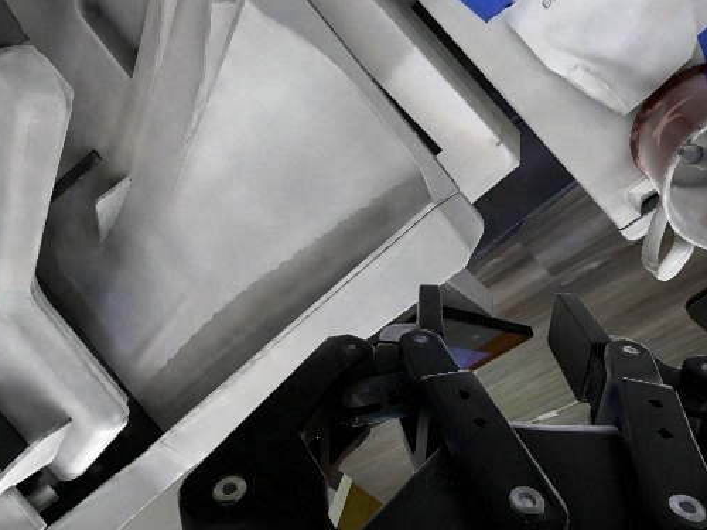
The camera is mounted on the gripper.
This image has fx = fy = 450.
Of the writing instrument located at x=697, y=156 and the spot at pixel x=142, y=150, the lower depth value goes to the writing instrument located at x=697, y=156.
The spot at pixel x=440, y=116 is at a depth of 13.2 in.
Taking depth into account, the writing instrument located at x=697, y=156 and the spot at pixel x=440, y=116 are 6.8 in apart.
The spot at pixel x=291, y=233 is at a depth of 10.4 in.
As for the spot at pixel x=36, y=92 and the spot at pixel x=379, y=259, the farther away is the spot at pixel x=379, y=259.
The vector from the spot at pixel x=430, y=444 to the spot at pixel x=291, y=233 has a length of 7.1 in.
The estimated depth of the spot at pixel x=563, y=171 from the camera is 19.8 in.
